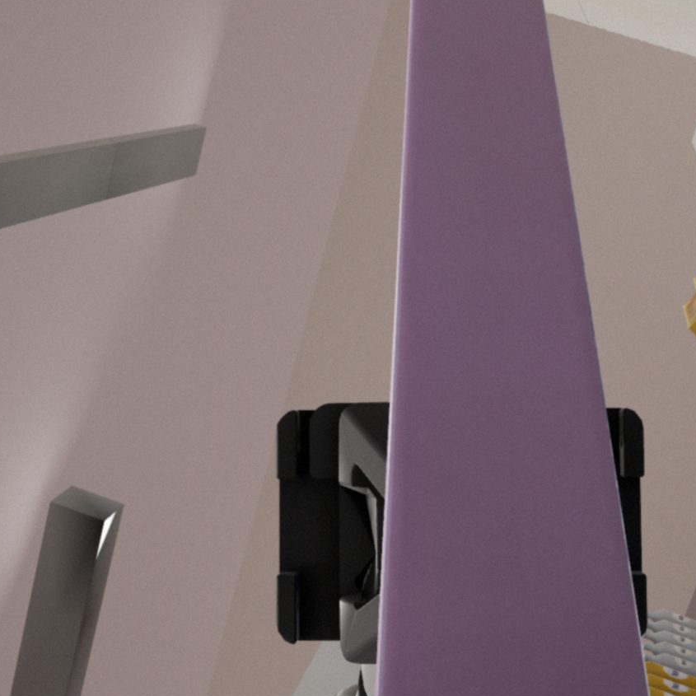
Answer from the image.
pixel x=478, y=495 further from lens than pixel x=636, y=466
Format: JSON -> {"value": false}
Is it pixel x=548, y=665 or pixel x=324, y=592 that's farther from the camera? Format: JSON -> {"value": "pixel x=324, y=592"}
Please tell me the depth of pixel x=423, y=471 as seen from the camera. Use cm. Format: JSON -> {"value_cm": 10.0}
